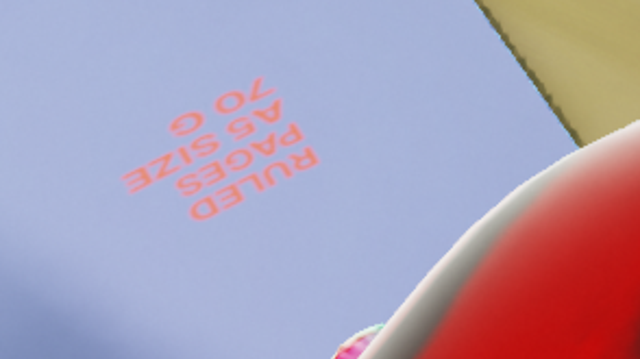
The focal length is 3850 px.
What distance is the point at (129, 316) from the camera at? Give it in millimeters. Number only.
903
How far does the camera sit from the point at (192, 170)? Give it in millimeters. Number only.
928
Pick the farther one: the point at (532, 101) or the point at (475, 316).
point at (532, 101)
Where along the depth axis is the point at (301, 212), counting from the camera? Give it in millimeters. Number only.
911
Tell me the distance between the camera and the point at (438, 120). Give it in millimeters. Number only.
922
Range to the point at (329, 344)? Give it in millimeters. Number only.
884
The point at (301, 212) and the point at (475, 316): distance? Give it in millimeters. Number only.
363
